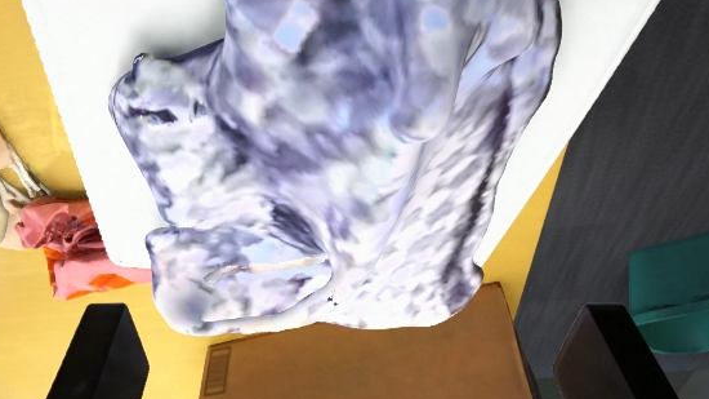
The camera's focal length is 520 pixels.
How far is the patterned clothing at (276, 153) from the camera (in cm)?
25.7
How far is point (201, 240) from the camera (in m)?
0.297
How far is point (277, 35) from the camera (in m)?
0.171
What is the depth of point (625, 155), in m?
1.485
